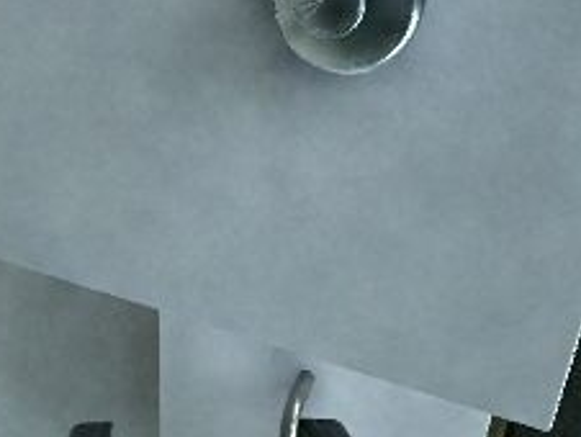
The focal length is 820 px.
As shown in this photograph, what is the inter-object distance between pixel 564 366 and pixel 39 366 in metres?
0.46

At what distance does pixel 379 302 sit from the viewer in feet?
0.52

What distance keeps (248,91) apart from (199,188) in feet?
0.08

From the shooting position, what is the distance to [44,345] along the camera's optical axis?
536 millimetres

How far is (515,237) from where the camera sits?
143 mm

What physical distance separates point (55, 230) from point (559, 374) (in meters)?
0.10

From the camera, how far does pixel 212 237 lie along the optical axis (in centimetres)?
16.4

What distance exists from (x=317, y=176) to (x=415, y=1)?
0.04 metres

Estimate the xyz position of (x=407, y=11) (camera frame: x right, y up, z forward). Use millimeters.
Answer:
(17, 30, 123)

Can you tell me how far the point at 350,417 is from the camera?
39.3 centimetres

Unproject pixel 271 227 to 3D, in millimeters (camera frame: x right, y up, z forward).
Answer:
(-4, -2, 158)

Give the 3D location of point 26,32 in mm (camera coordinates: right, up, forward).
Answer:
(-51, 36, 154)

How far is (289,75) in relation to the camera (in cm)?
14.1

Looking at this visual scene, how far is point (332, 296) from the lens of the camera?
6.34 inches

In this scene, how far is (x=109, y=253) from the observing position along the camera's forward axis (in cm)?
17.5

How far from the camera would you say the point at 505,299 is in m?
0.15
